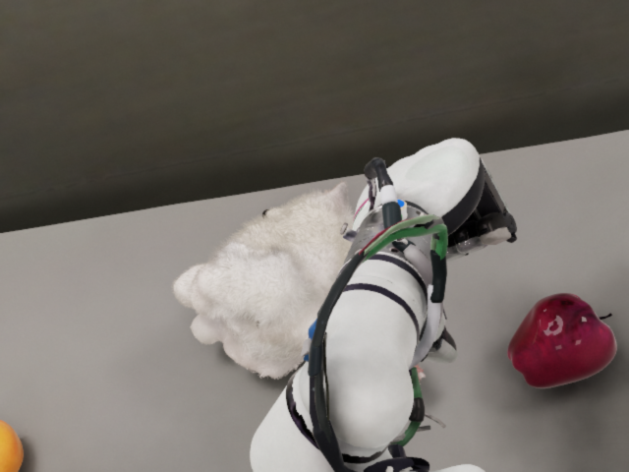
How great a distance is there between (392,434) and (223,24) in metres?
0.705

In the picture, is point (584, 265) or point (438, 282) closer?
point (438, 282)

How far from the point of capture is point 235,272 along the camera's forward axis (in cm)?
77.0

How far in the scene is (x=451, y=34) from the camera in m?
1.062

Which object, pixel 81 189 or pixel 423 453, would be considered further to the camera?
pixel 81 189

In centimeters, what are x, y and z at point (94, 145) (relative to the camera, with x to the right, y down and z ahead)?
(-28.6, -11.8, 118.2)

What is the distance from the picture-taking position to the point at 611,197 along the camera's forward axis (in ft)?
2.891

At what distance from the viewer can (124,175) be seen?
1.233m

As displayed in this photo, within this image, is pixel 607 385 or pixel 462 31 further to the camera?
pixel 462 31

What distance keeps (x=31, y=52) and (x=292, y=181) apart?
1.275ft

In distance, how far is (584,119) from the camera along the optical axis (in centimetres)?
119.1

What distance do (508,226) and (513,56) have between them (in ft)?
1.588

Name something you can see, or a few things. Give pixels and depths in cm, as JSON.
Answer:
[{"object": "red apple", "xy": [553, 324], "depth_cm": 74.1}]

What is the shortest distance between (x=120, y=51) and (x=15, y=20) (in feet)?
0.392

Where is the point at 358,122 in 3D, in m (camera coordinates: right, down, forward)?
(0.056, -0.147, 1.173)

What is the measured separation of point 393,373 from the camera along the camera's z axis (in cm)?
43.4

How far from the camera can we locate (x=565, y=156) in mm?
923

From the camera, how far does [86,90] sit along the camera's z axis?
3.621ft
